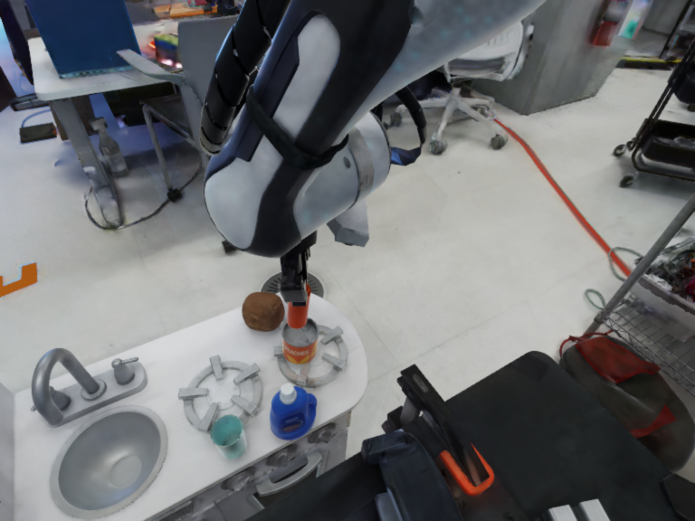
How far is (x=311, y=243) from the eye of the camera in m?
0.522

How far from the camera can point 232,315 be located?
2.693ft

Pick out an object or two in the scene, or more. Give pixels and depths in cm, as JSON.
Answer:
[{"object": "metal sink bowl", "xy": [134, 457], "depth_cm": 67.7}, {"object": "white chair", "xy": [466, 66], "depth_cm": 199.6}, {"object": "mint green cup", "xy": [222, 435], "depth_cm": 62.6}, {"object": "blue detergent bottle", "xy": [295, 421], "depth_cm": 61.1}]

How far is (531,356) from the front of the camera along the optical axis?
41.6 centimetres

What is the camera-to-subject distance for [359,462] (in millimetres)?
335

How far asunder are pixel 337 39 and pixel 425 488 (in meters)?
0.294

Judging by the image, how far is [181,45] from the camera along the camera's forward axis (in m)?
1.140

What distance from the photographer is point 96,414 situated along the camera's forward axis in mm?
665

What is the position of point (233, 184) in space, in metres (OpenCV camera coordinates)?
(-0.083, -0.056, 0.293)

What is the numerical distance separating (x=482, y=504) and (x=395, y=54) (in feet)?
1.048

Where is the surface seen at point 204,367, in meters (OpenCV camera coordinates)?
(-0.263, 0.197, 0.734)

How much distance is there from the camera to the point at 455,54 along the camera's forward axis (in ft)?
0.689

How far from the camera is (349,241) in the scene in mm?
471

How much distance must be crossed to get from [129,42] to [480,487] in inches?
64.39

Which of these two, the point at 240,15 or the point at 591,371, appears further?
the point at 591,371

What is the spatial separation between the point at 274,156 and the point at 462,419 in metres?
0.282

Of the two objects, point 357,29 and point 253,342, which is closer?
point 357,29

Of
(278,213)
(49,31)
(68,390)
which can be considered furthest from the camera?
(49,31)
